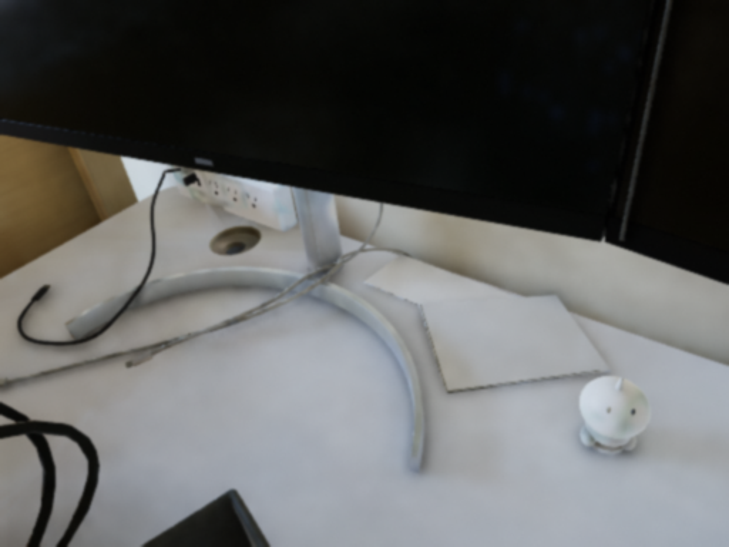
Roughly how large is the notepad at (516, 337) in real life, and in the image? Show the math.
Physical span: about 14.2 cm
Edges: (433, 349), (580, 329)
Span in pixels = sqrt((580 - 433)^2 + (349 - 329)^2) = 148 px
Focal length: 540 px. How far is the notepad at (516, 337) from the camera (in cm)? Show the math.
Distance from the camera = focal length * physical span / span in pixels = 540 * 14.2 / 148 = 51.8 cm
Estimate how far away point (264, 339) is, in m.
0.562
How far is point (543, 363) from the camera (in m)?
0.492
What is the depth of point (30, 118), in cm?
52.0
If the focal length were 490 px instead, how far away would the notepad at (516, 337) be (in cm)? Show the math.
Distance from the camera = focal length * physical span / span in pixels = 490 * 14.2 / 148 = 47.0 cm
